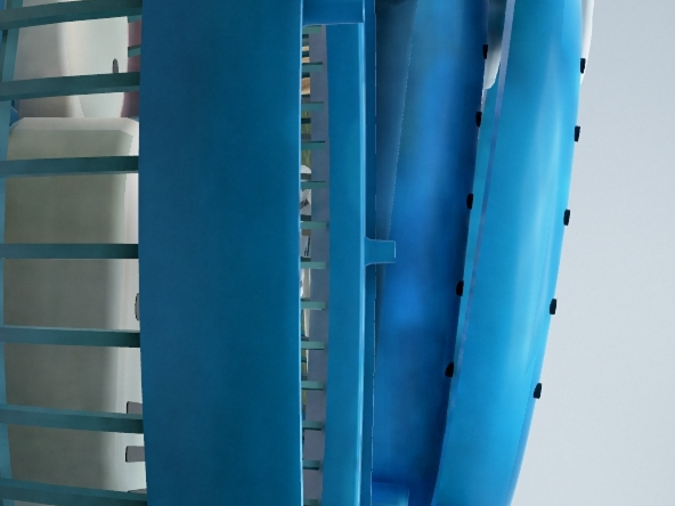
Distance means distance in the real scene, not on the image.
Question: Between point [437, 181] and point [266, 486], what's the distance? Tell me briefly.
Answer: Around 0.290 metres.

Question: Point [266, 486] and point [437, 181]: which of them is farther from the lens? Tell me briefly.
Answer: Point [437, 181] is further away.

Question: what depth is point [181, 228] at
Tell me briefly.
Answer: Maybe 0.168 metres.

